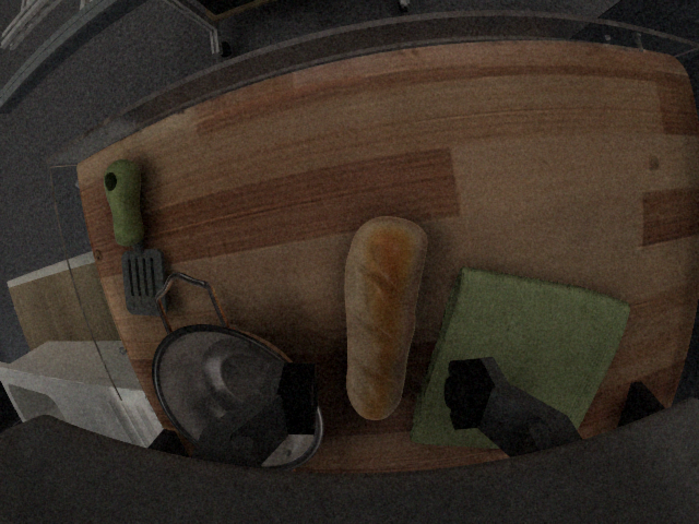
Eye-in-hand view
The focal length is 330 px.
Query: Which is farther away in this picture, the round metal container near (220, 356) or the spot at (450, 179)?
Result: round metal container near (220, 356)
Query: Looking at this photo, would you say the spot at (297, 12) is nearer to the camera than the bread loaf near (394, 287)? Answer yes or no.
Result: No
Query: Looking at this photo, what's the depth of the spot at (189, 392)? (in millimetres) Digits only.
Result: 173
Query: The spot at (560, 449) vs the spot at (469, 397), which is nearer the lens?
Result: spot at (560, 449)
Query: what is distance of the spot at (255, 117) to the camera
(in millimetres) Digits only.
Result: 141
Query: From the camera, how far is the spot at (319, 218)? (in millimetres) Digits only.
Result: 150
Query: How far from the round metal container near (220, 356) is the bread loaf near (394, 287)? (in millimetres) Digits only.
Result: 113
